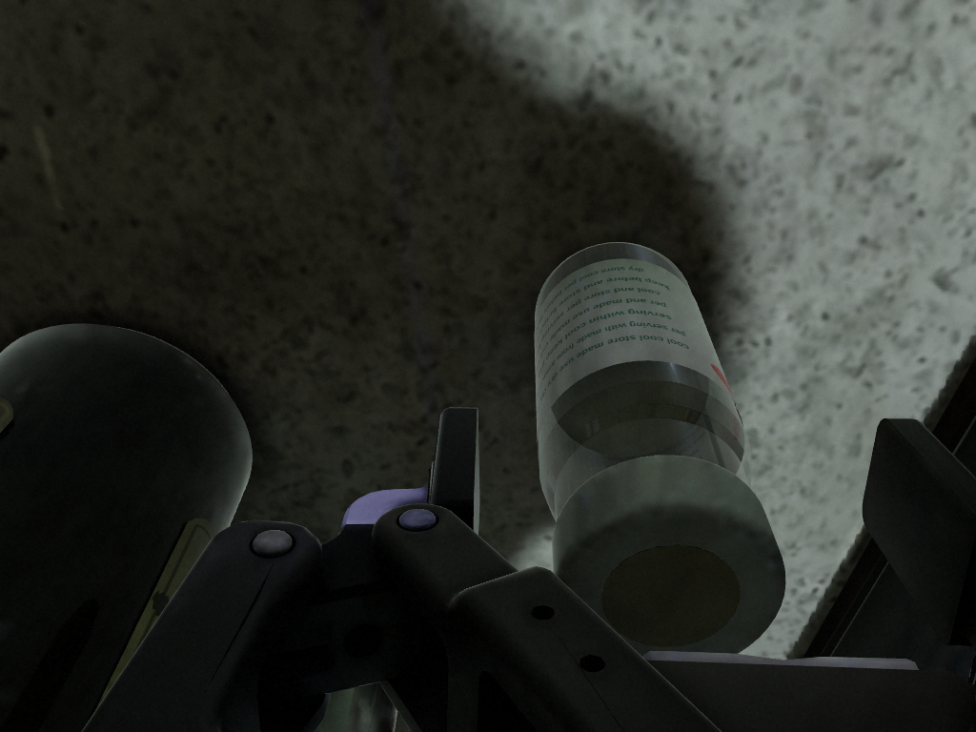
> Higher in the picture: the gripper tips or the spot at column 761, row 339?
The spot at column 761, row 339.
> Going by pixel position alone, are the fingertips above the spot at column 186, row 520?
Yes.
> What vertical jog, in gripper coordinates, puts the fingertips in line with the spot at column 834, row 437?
Down: 1.9 inches.
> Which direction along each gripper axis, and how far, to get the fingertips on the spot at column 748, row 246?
Right: 1.4 inches / up: 0.6 inches / forward: 3.6 inches.
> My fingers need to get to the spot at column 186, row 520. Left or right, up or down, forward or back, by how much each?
Left: 4.4 inches / down: 1.8 inches / forward: 1.6 inches.
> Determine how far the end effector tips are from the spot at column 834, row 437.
Approx. 5.2 inches.
